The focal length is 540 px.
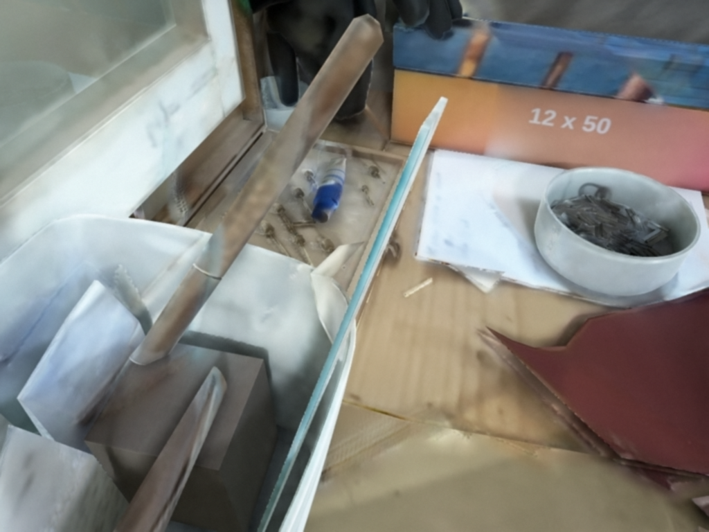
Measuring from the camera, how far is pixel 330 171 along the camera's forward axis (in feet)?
1.28

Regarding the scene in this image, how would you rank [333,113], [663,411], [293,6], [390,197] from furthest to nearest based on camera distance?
[293,6]
[390,197]
[663,411]
[333,113]

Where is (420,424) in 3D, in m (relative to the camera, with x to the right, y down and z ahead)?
(0.034, 0.083, 0.279)

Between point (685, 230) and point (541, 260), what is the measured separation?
3.63 inches

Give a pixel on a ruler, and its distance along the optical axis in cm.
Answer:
(349,320), 13.1 cm

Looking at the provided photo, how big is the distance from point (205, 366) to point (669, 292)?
29.6 centimetres

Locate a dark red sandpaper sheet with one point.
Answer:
(625,372)

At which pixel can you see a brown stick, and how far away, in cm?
[199, 419], 18.4 cm

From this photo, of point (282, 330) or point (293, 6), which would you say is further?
point (293, 6)

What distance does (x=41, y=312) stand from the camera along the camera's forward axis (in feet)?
0.69

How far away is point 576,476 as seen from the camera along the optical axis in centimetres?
26.0

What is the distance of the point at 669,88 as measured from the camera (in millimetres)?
380

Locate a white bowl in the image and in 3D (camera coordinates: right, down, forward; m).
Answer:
(604, 272), at (0.153, 0.004, 0.327)

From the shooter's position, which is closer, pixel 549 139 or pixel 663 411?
pixel 663 411

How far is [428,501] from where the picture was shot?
0.823 feet

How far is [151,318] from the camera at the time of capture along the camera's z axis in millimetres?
245

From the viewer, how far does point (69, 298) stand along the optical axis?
22.2cm

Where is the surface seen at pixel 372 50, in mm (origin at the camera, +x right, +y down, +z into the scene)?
(5, -65, 161)

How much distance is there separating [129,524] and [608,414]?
234 mm

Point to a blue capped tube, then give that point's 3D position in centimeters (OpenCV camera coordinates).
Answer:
(329,190), at (-1.7, -5.2, 36.7)

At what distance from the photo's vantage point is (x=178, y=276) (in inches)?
8.71

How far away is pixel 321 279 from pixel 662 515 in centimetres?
19.9
